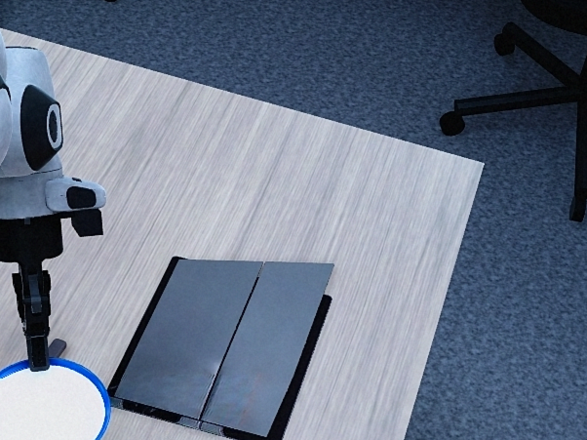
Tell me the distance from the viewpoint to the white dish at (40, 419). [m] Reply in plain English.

1.45 meters.

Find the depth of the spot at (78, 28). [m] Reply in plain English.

The spot at (78, 28) sits about 3.24 meters away.

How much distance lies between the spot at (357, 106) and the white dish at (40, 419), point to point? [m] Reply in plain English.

Estimated: 1.81 meters.

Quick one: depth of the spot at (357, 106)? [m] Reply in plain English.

3.14 meters from the camera.

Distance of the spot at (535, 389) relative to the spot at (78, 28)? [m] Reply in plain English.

I get 1.43 meters.

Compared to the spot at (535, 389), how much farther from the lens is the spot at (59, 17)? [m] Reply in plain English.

Just about 0.67 meters.

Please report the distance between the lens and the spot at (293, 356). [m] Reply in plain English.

It's about 1.62 meters away.

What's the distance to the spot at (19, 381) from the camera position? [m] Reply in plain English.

1.46 meters, roughly.

